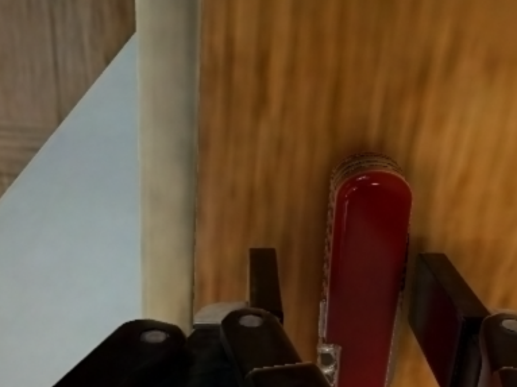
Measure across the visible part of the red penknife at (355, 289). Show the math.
Real size ≈ 2.1 cm
Endpoints: (322, 287), (403, 293)
Apparent size = sqrt((403 - 322)^2 + (293 - 287)^2) = 81 px
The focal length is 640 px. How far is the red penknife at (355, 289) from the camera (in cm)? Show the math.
Distance = focal length * real size / apparent size = 640 * 2.1 / 81 = 16.6 cm
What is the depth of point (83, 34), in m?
0.858
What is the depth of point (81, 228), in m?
0.326
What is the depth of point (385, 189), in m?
0.150
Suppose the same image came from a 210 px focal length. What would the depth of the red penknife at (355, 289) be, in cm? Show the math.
Distance = focal length * real size / apparent size = 210 * 2.1 / 81 = 5.4 cm
